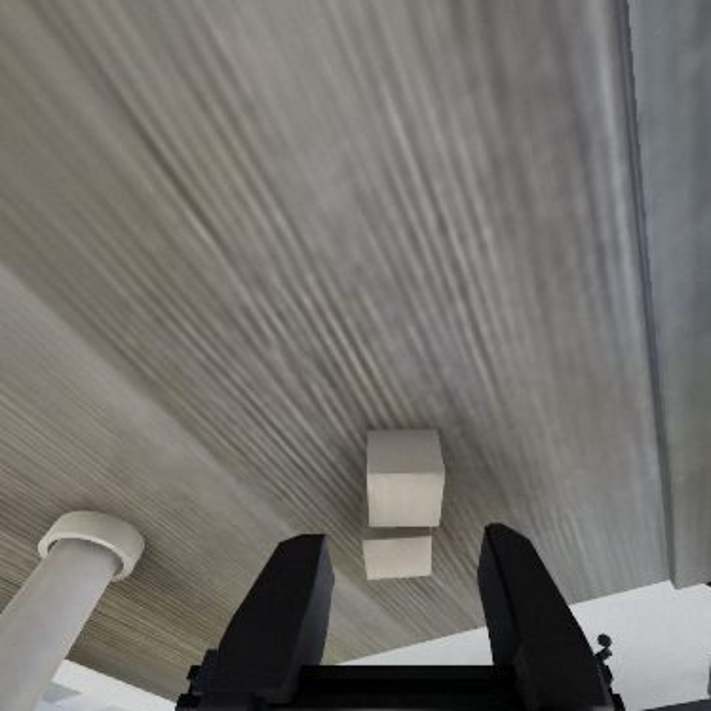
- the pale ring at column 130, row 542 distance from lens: 0.19 m
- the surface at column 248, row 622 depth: 0.08 m
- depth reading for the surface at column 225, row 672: 0.07 m
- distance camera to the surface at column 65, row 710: 0.40 m
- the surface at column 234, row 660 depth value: 0.07 m
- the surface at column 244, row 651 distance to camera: 0.08 m
